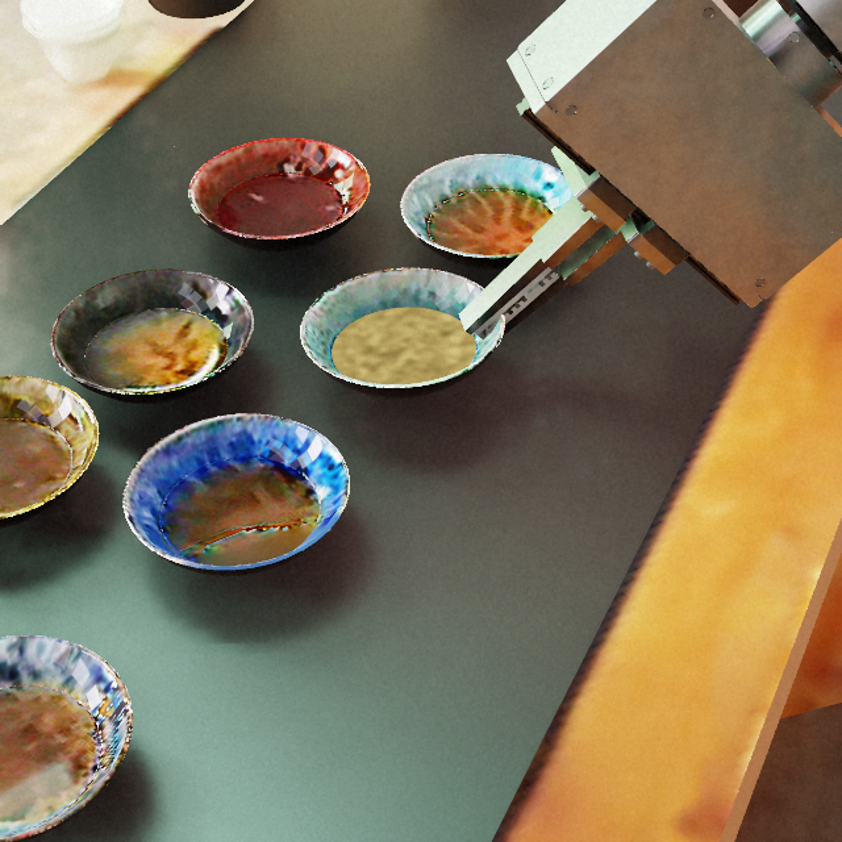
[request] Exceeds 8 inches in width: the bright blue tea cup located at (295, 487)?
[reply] No.
